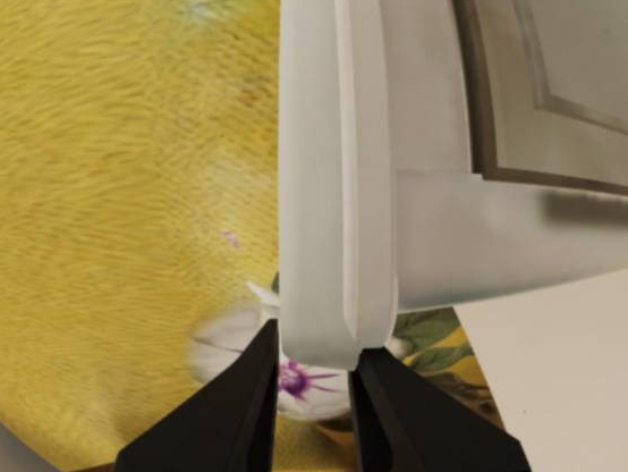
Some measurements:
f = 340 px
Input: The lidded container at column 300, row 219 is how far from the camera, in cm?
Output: around 8.4cm
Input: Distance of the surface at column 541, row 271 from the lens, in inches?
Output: around 3.4in
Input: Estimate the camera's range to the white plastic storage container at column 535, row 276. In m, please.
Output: around 0.087m
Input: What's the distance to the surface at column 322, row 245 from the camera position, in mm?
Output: around 84mm
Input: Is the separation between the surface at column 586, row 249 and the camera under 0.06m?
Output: no
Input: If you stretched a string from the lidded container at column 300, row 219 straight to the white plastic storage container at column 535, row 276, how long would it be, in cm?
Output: around 7.2cm
